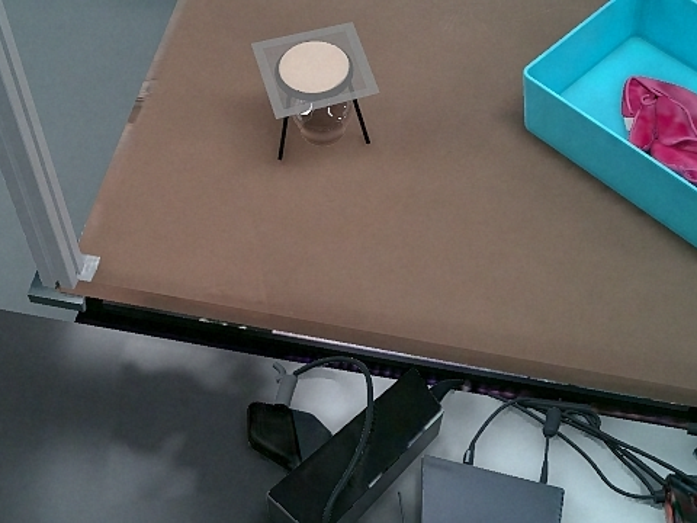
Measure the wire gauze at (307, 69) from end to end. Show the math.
Actual size ≈ 12.6 cm
Edges: (263, 81), (365, 55)
Apparent size = √((365 − 263)² + (81 − 55)²) = 105 px
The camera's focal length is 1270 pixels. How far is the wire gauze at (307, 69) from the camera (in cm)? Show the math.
Depth = focal length × actual size / apparent size = 1270 × 12.6 / 105 = 152.4 cm
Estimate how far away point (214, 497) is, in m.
1.370
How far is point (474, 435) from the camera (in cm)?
138.6
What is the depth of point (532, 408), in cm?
139.8
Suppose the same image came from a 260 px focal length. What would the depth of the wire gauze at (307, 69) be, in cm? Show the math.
Depth = focal length × actual size / apparent size = 260 × 12.6 / 105 = 31.2 cm
